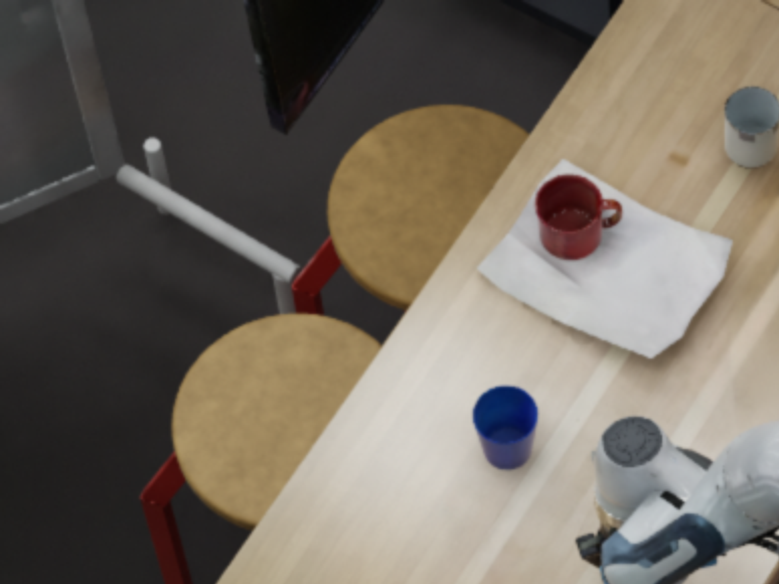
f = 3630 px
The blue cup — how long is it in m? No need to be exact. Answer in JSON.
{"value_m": 0.1}
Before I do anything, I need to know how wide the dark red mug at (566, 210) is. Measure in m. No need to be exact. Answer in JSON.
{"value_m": 0.1}
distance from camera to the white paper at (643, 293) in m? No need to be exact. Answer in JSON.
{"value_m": 4.7}
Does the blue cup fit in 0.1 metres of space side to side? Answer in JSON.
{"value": true}
